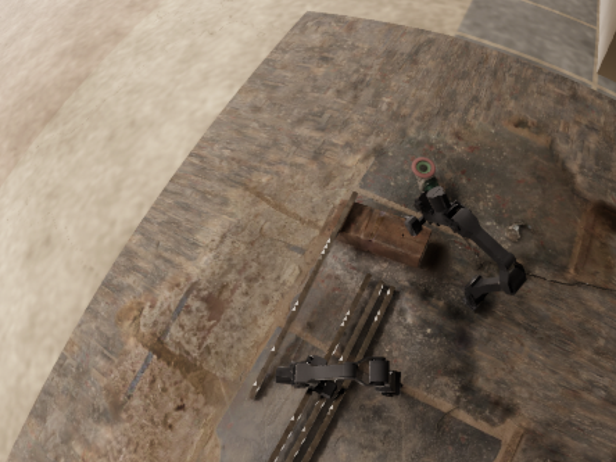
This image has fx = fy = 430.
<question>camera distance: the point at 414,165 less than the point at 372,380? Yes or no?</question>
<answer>no</answer>
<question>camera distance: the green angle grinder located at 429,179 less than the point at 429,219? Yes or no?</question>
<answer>no</answer>
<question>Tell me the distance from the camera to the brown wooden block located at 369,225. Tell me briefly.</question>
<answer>1.67 meters or so.</answer>
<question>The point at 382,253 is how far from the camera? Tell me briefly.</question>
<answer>Maybe 1.68 meters.</answer>
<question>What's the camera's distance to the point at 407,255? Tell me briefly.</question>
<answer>1.60 meters or so.</answer>
